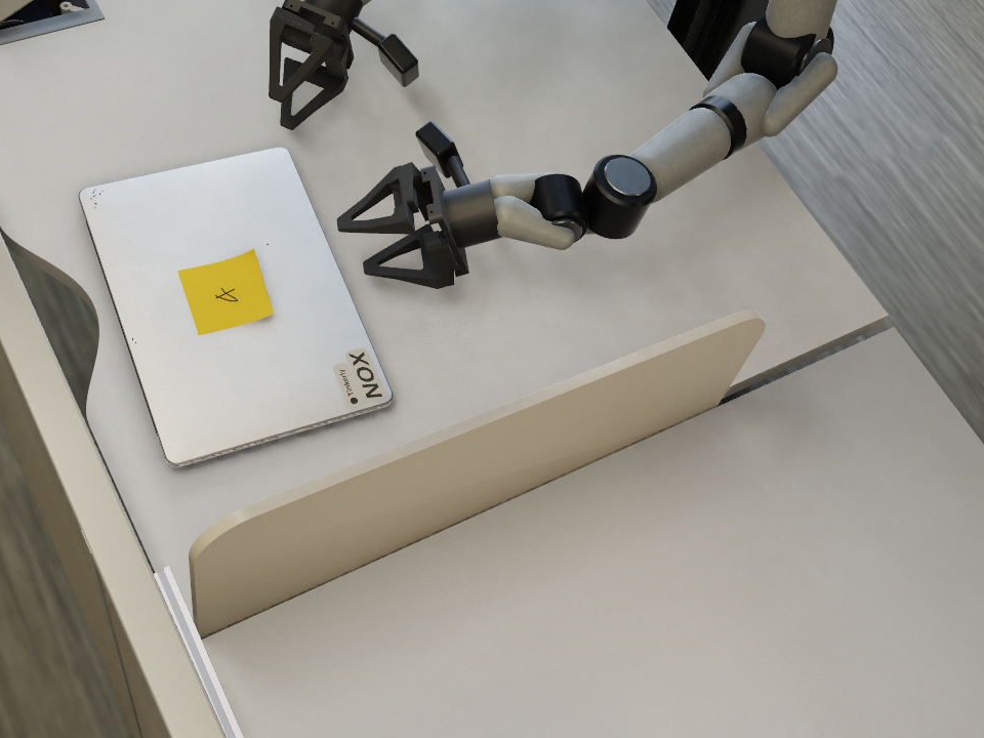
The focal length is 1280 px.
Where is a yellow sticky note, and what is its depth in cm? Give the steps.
Pixel: (224, 284)
Opposite edges: (188, 304), (263, 281)
Size in pixels = √((263 − 188)² + (304 − 281)²) = 78 px
Real size ≈ 7.4 cm
Depth = focal length × real size ÷ size in pixels = 1280 × 7.4 ÷ 78 = 121.4 cm
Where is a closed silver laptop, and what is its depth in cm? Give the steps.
Pixel: (311, 333)
Opposite edges: (123, 334), (337, 263)
Size in pixels = √((337 − 123)² + (334 − 263)²) = 225 px
Real size ≈ 21.9 cm
Depth = focal length × real size ÷ size in pixels = 1280 × 21.9 ÷ 225 = 124.6 cm
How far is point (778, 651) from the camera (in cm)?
116.2
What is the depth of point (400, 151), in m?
1.39
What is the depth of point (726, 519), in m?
1.22
